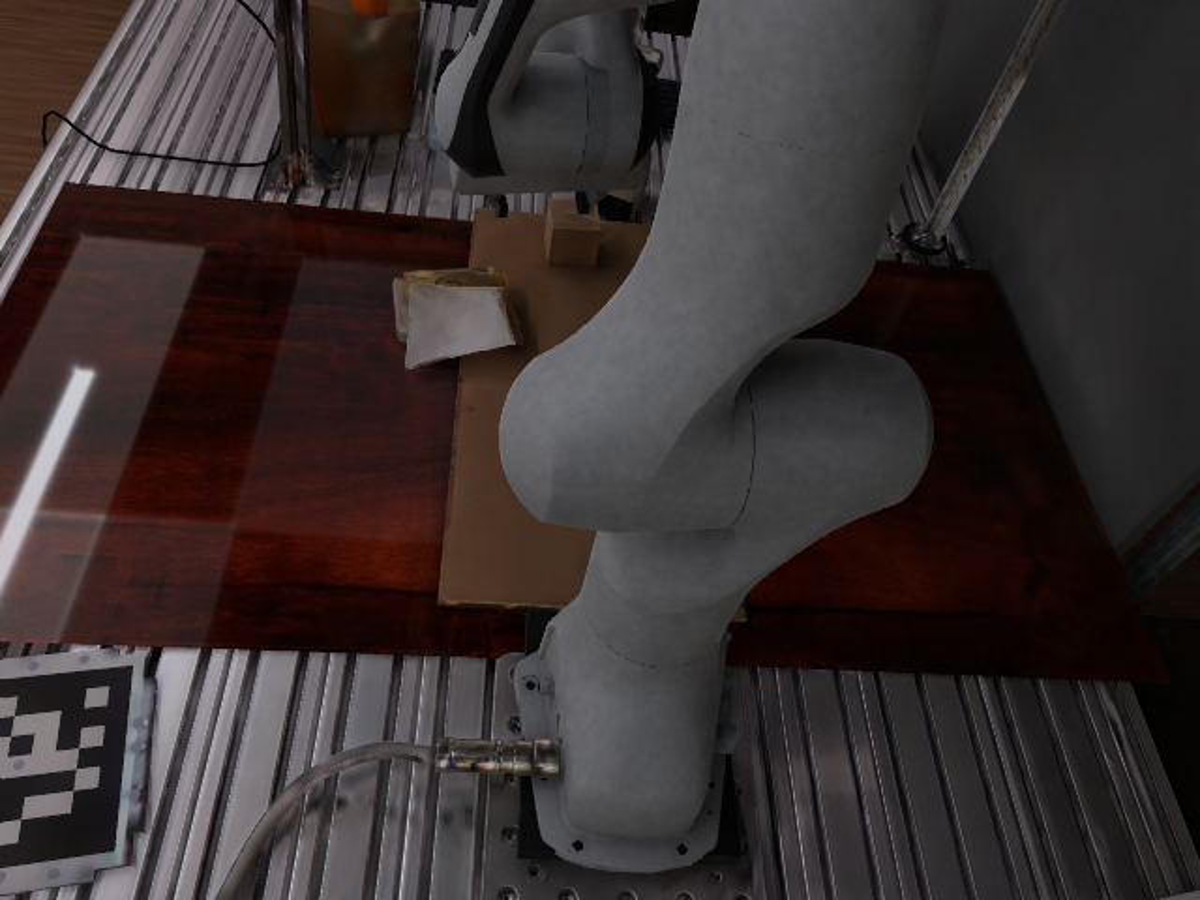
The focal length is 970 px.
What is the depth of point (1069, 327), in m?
1.143
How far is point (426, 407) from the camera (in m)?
1.028
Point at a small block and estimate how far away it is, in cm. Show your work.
Position in the image: (565, 231)
Edge pixels: (546, 233), (601, 233)
Apparent span = 601 - 546 = 55 px
Real span ≈ 6.7 cm
Distance from the camera = focal length × real span / apparent span = 970 × 6.7 / 55 = 118.2 cm
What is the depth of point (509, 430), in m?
0.525
